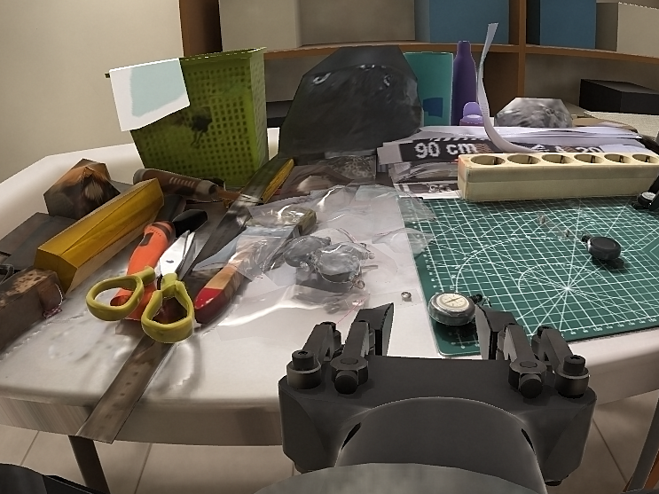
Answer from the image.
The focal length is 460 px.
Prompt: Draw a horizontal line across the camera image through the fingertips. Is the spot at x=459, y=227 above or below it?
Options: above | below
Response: above

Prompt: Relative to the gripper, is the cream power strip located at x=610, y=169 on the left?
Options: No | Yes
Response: No

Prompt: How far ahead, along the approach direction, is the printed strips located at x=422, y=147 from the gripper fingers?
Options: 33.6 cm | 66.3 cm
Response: 33.6 cm

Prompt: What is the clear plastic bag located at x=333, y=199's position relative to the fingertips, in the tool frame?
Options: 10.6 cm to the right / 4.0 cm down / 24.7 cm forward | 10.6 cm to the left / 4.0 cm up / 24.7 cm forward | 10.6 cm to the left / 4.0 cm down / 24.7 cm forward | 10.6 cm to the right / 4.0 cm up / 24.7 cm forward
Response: 10.6 cm to the left / 4.0 cm up / 24.7 cm forward

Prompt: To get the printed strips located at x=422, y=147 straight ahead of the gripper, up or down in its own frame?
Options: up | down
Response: up

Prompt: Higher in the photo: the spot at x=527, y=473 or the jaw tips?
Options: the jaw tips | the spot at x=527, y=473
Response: the jaw tips

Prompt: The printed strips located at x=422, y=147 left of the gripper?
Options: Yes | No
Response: Yes

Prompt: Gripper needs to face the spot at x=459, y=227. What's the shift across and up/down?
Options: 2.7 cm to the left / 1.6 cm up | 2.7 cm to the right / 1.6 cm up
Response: 2.7 cm to the right / 1.6 cm up

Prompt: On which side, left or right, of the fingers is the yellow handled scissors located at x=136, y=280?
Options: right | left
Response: left

